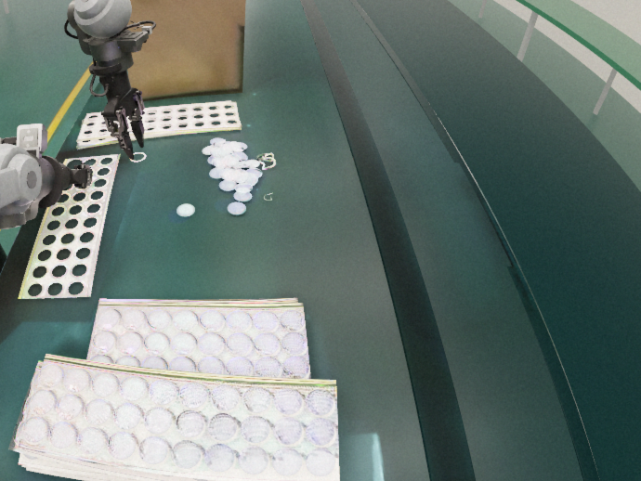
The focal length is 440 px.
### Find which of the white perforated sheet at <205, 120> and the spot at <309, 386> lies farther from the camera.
white perforated sheet at <205, 120>

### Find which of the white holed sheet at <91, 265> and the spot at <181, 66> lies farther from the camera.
spot at <181, 66>

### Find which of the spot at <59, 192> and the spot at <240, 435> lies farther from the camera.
spot at <59, 192>

